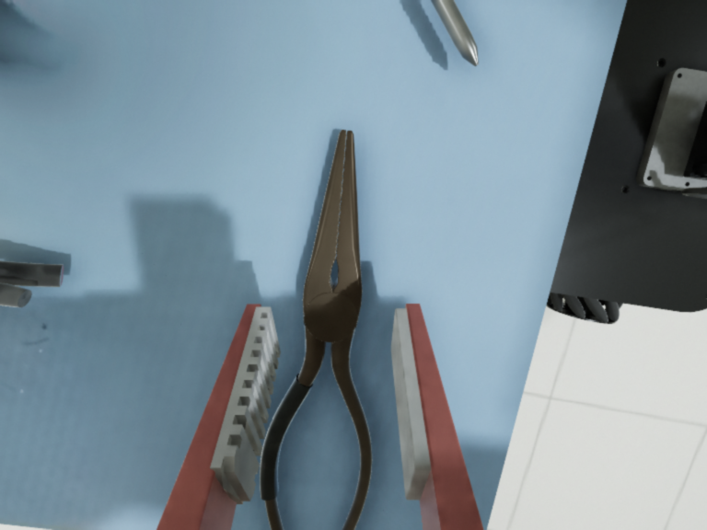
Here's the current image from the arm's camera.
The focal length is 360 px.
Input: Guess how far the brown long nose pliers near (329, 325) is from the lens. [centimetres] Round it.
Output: approx. 12 centimetres
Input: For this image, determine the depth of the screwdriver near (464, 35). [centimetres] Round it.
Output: approx. 10 centimetres
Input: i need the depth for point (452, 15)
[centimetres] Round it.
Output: approx. 10 centimetres
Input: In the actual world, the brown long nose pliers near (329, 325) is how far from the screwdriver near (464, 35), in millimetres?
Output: approx. 94 millimetres
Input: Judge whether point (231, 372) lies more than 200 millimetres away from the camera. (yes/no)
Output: no
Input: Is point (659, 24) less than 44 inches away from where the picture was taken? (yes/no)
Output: yes
